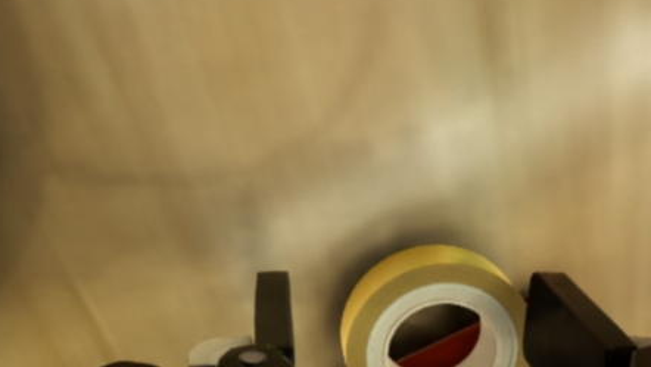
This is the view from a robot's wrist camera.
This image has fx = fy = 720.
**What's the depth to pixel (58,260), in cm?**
Roughly 16.0 cm

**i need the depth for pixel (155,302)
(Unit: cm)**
Roughly 17.2 cm

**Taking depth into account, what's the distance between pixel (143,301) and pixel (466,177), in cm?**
Roughly 8.3 cm

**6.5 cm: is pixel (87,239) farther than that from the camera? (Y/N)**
Y

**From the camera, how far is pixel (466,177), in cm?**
Roughly 17.3 cm

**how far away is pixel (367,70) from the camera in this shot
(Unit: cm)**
Roughly 15.3 cm

